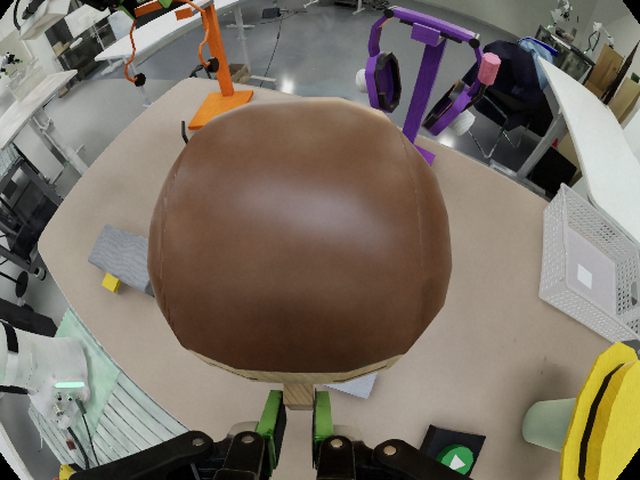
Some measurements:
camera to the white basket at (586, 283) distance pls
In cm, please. 31.8 cm
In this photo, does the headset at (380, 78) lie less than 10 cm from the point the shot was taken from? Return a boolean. false
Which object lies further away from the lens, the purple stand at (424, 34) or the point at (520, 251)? the point at (520, 251)
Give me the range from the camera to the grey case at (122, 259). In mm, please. 301 mm
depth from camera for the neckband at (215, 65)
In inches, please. 11.4 in
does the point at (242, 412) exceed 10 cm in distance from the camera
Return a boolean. true
